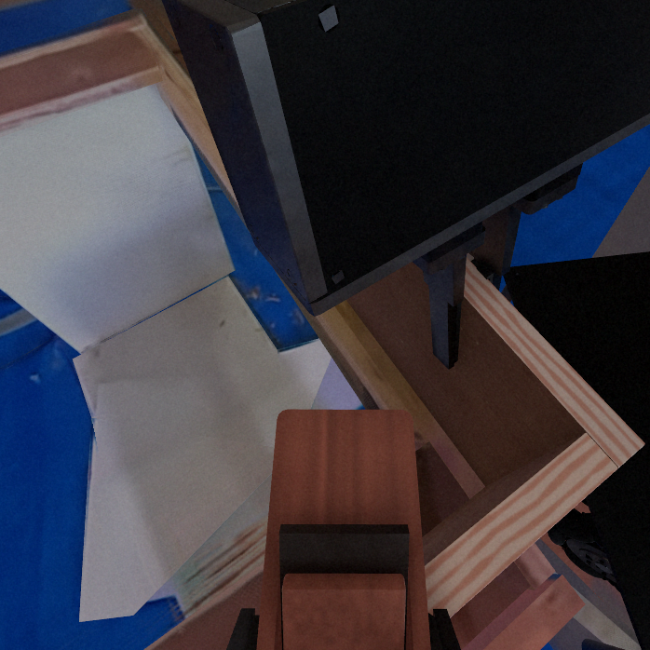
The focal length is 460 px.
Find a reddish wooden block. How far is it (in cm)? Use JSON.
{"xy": [318, 544], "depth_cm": 10.6}
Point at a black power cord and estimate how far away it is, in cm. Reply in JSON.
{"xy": [17, 360], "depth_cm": 95.2}
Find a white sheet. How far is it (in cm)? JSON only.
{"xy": [152, 423], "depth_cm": 86.8}
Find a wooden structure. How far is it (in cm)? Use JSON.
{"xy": [72, 195], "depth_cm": 70.1}
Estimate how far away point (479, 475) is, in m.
0.292
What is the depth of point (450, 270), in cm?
18.0
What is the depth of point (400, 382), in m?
0.328
